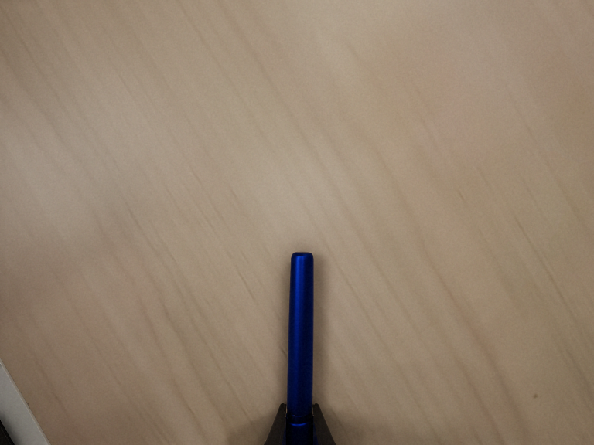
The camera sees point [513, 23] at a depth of 154 mm.
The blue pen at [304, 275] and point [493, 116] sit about 122 mm from each other.
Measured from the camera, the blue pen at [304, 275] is 139 mm away.
